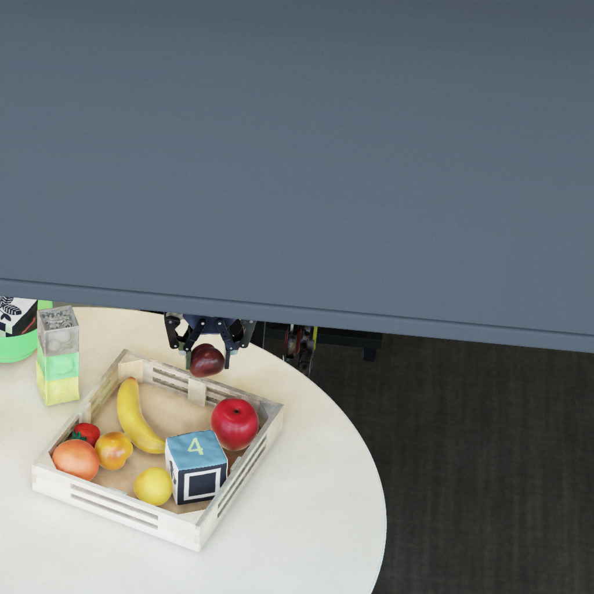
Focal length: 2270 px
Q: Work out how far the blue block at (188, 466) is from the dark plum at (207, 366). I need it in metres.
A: About 0.18 m
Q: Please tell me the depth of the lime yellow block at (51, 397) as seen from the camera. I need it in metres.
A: About 3.58 m
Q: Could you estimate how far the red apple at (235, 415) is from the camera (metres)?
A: About 3.48 m
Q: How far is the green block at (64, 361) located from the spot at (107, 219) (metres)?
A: About 1.48 m
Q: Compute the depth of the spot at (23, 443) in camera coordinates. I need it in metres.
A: About 3.52 m
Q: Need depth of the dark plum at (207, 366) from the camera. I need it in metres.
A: About 3.49 m
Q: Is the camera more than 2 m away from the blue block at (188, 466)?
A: Yes
